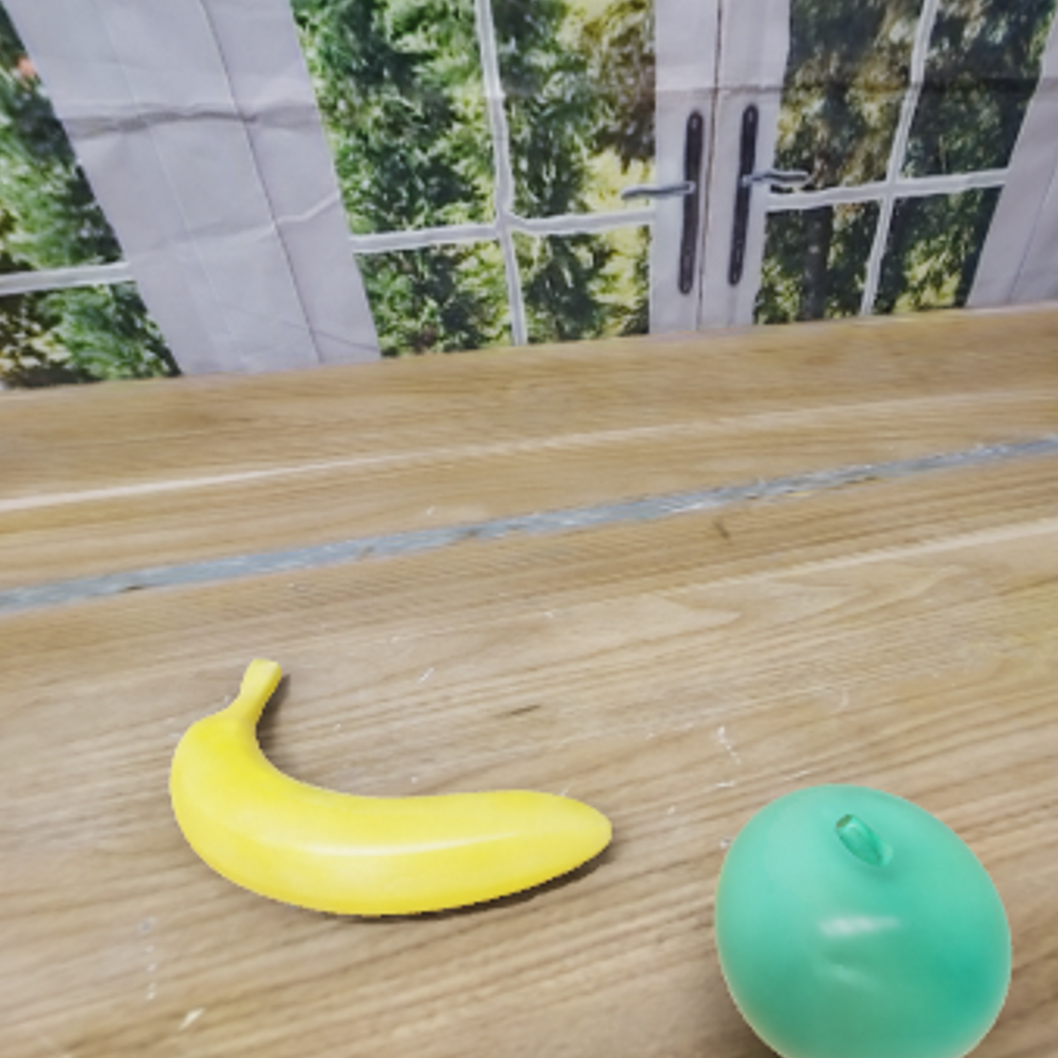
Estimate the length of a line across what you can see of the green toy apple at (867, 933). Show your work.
Real span ≈ 6.7 cm
Endpoints: (714, 933), (1011, 933)
Span in the image = 1011 - 714 = 297 px
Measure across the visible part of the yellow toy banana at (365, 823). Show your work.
Real span ≈ 12.9 cm
Endpoints: (181, 739), (515, 892)
Span in the image = √((515 - 181)² + (892 - 739)²) = 367 px
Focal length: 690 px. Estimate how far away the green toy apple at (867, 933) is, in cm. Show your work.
Depth = focal length × real span / span in the image = 690 × 6.7 / 297 = 15.6 cm
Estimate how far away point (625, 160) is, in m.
0.524
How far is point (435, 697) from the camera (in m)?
0.295
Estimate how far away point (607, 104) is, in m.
0.497
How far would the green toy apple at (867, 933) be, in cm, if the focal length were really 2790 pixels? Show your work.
Depth = focal length × real span / span in the image = 2790 × 6.7 / 297 = 62.9 cm
